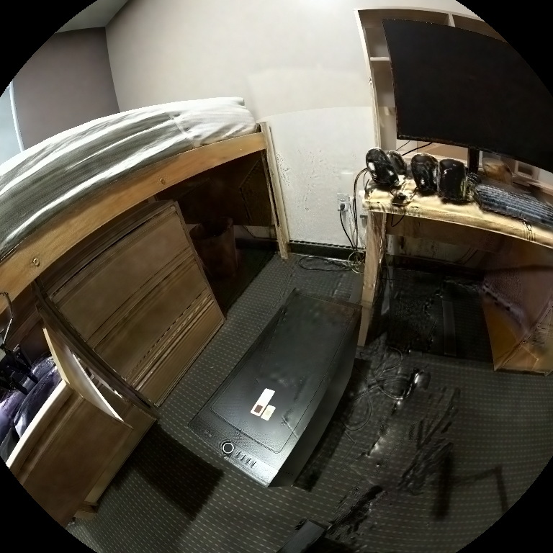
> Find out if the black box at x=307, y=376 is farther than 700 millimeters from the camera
nope
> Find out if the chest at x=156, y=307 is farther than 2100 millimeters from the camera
nope
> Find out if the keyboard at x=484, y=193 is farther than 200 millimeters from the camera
yep
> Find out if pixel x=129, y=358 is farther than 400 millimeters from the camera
yep
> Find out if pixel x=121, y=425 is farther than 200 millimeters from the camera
yep
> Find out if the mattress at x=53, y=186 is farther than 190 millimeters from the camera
yep
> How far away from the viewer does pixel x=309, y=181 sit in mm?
1353 millimeters
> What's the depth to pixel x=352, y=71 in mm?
801 millimeters
